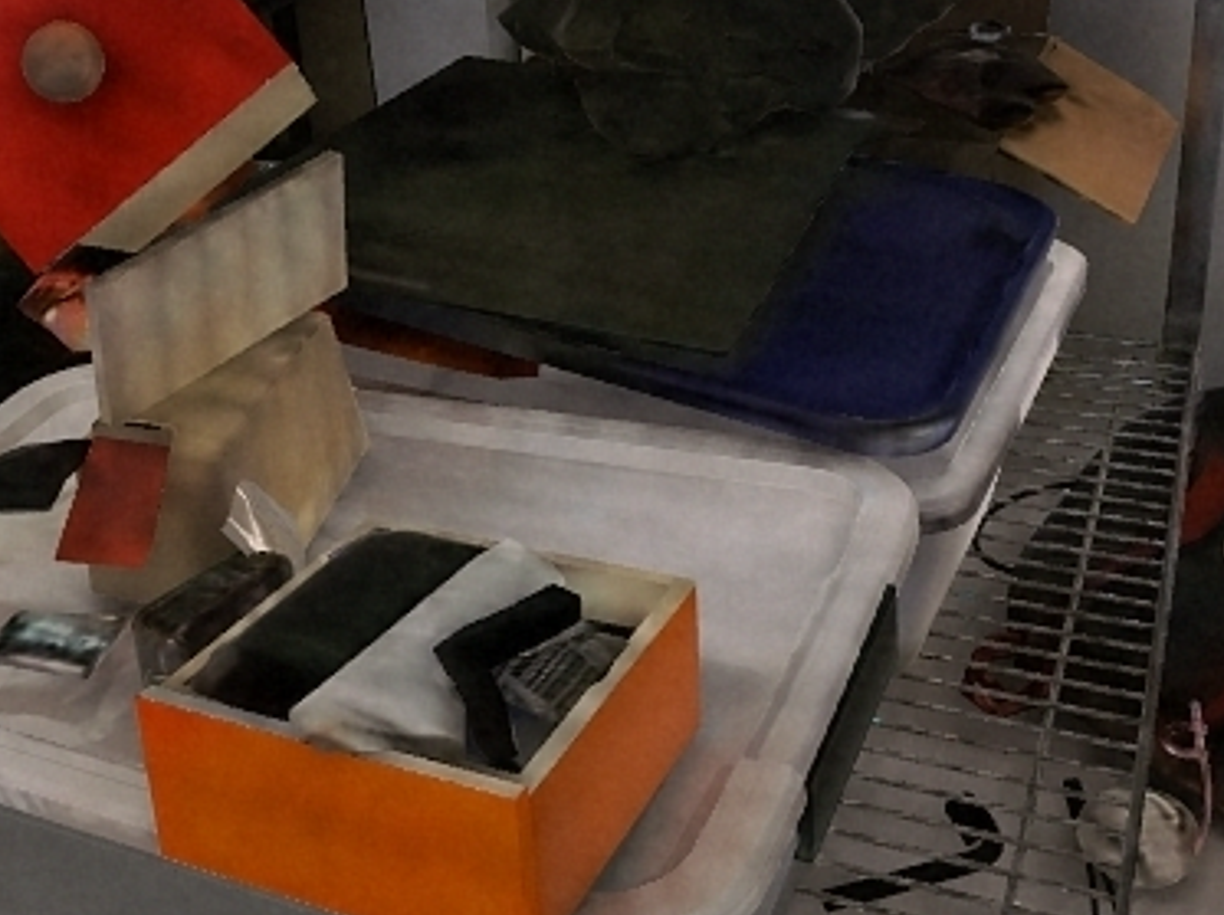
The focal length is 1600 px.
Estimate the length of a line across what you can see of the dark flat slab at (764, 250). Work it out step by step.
Actual size ≈ 38.9 cm
Edge pixels: (338, 129), (1013, 322)
Size in pixels = √((1013 − 338)² + (322 − 129)²) = 702 px
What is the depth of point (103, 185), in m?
0.54
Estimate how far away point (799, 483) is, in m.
0.69
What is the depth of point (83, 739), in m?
0.59
